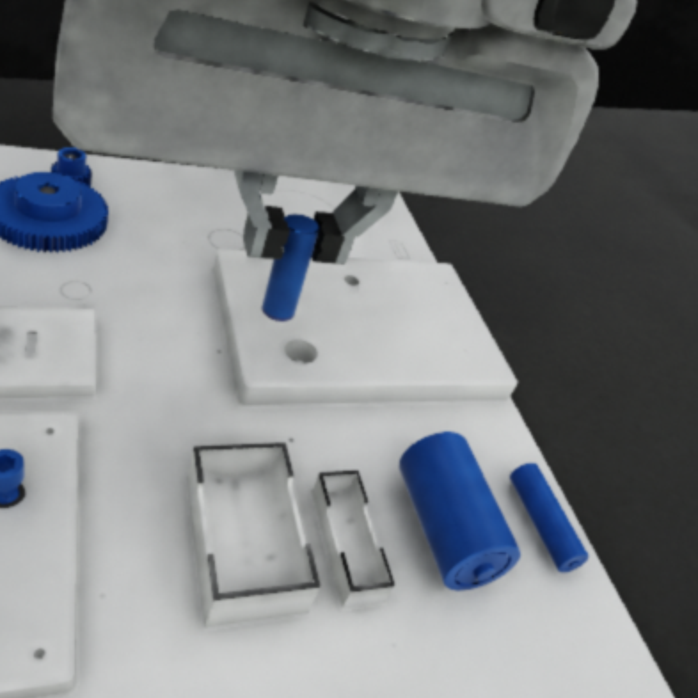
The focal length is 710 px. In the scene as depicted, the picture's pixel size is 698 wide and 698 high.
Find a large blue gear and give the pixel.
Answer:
[18, 198]

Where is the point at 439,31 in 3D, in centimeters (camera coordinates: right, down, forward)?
(3.0, -10.7, 23.5)

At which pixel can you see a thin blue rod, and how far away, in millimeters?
(565,537), 316 millimeters

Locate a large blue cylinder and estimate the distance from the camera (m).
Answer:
(469, 501), 0.292 m

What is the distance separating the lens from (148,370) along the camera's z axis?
0.342 metres

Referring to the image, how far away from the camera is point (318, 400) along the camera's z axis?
352 millimetres

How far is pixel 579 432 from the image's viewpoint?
40.4 cm

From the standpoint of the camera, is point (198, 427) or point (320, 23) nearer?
point (320, 23)

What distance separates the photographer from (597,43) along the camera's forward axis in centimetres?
24.7

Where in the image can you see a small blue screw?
(0, 462)

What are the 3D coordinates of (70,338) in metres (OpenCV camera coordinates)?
(-0.128, -0.005, 0.331)

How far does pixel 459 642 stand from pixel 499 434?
0.120 meters

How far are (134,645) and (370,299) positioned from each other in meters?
0.220

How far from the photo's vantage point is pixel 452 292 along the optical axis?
43.3 cm

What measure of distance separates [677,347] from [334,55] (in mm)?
361

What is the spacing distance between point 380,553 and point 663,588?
0.149m

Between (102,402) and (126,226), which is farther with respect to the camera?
(126,226)

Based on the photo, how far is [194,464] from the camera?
28.9 centimetres

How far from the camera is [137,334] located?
357 mm

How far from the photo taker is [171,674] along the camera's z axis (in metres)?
0.247

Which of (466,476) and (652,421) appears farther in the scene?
(652,421)
